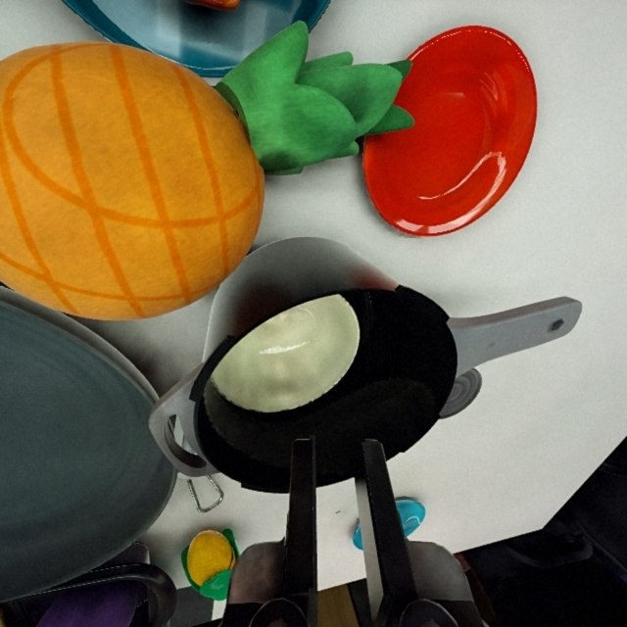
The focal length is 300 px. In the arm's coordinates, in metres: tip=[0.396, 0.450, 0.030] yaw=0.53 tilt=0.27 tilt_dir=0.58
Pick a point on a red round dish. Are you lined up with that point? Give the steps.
Red round dish: at (471, 84)
Where the gripper would land: (281, 311)
Gap right in the picture ≈ 0.108 m
Gap up in the picture ≈ 0.117 m
Picture right, in the arm's axes = (cos(yaw), sin(yaw)) = (cos(0.53), sin(0.53)) = (0.863, 0.506)
Picture up, in the arm's axes = (-sin(yaw), cos(yaw)) = (-0.506, 0.863)
Move = gap right × picture right + gap up × picture up = 0.108 × (0.863, 0.506) + 0.117 × (-0.506, 0.863) = (0.034, 0.156) m
Goal = tip + move = (0.396, 0.450) + (0.034, 0.156) = (0.430, 0.606) m
Length of the move = √(0.034² + 0.156²) = 0.160 m
Lined up (within 0.02 m)? 0.160 ≥ 0.02, so no
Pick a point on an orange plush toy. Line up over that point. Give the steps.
Orange plush toy: at (135, 173)
Where the gripper would land: (281, 311)
Gap right in the picture ≈ -0.046 m
Gap up in the picture ≈ 0.084 m
Picture right, in the arm's axes = (cos(yaw), sin(yaw)) = (cos(0.53), sin(0.53)) = (0.863, 0.506)
Picture up, in the arm's axes = (-sin(yaw), cos(yaw)) = (-0.506, 0.863)
Move = gap right × picture right + gap up × picture up = -0.046 × (0.863, 0.506) + 0.084 × (-0.506, 0.863) = (-0.082, 0.049) m
Goal = tip + move = (0.396, 0.450) + (-0.082, 0.049) = (0.314, 0.499) m
Length of the move = √((-0.082)² + 0.049²) = 0.096 m
Lined up before the move (within 0.02 m)? 0.096 ≥ 0.02, so no
